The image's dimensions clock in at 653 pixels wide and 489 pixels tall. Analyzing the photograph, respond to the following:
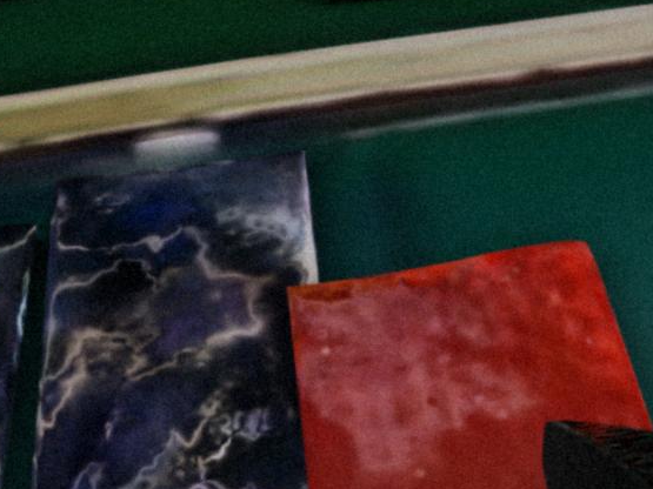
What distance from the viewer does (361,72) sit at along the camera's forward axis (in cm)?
31.3

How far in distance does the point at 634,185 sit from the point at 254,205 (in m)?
0.122

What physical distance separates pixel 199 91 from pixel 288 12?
56mm

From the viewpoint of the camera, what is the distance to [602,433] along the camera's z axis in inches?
5.45

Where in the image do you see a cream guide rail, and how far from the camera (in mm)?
[533, 41], 317 mm

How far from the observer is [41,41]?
1.120 ft

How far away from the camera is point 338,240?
285mm

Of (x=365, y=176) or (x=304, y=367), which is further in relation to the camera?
(x=365, y=176)

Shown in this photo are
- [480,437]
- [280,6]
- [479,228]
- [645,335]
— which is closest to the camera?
[480,437]

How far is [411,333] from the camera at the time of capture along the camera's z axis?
0.243 metres

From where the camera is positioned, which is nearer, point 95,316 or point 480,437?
point 480,437

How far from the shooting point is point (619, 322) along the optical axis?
0.866 feet

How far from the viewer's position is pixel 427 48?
0.317 metres

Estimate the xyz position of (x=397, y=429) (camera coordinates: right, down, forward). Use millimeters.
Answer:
(18, 46, 229)

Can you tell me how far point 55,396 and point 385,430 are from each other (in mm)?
91

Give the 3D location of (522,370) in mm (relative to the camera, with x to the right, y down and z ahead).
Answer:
(51, 33, 235)

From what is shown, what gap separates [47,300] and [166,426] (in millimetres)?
55

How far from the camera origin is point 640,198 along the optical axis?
28.8 centimetres
